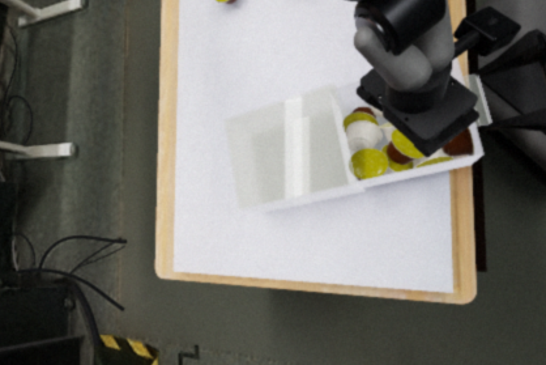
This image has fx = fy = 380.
Q: Calculate the distance from the clear plastic case at pixel (295, 143) to the green-lidded pod at pixel (362, 113).
(A) 115 millimeters
(B) 200 millimeters
(C) 346 millimeters
A: (A)
Q: What is the width of the clear plastic case at pixel (295, 143)?
(A) 184 millimeters
(B) 44 millimeters
(C) 376 millimeters
(D) 90 millimeters
A: (A)
Q: Depth of the green-lidded pod at pixel (362, 113) from the viewer?
(A) 1003 millimeters
(B) 590 millimeters
A: (B)
